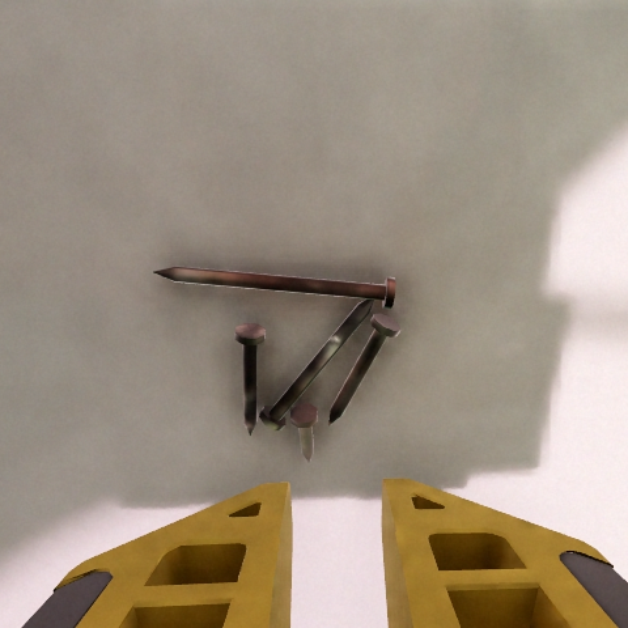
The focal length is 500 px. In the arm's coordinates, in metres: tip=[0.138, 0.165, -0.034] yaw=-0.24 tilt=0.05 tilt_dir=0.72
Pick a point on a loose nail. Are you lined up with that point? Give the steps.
Loose nail: pixel (268, 283)
Going straight down, the gripper lands at: (332, 431)
Error right in the image ≈ -0.011 m
Error up in the image ≈ 0.036 m
Image right, in the arm's axes = (cos(yaw), sin(yaw)) = (cos(-0.24), sin(-0.24)) = (0.971, -0.238)
Image up, in the arm's axes = (-sin(yaw), cos(yaw)) = (0.238, 0.971)
Move = error right * image right + error up * image up = -0.011 * (0.971, -0.238) + 0.036 * (0.238, 0.971) = (-0.002, 0.038) m
New position = tip + move = (0.138, 0.165) + (-0.002, 0.038) = (0.136, 0.203) m
Distance to move = sqrt((-0.002)^2 + 0.038^2) = 0.038 m
Lined up (within 0.02 m)? 0.038 >= 0.02, so no
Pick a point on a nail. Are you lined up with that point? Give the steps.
Nail: pixel (309, 414)
Going straight down, the gripper lands at: (332, 431)
Error right in the image ≈ -0.005 m
Error up in the image ≈ 0.007 m
Image right, in the arm's axes = (cos(yaw), sin(yaw)) = (cos(-0.24), sin(-0.24)) = (0.971, -0.238)
Image up, in the arm's axes = (-sin(yaw), cos(yaw)) = (0.238, 0.971)
Move = error right * image right + error up * image up = -0.005 * (0.971, -0.238) + 0.007 * (0.238, 0.971) = (-0.003, 0.008) m
New position = tip + move = (0.138, 0.165) + (-0.003, 0.008) = (0.135, 0.173) m
Distance to move = sqrt((-0.003)^2 + 0.008^2) = 0.009 m
Lined up (within 0.02 m)? 0.009 < 0.02, so yes
